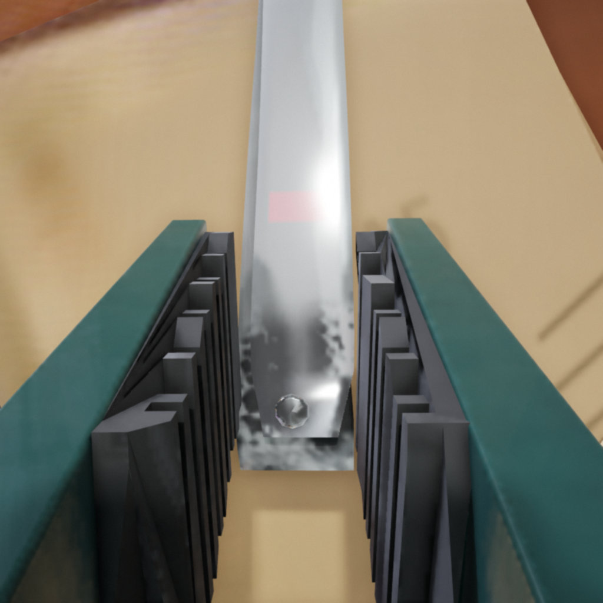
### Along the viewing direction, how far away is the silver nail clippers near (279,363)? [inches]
Around 3.3 in

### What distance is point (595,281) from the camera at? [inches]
Around 4.6 in

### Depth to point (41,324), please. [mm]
Around 115 mm

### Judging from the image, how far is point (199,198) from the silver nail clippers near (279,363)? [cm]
Around 4.6 cm

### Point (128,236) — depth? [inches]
Around 4.6 in

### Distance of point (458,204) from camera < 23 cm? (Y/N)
Y

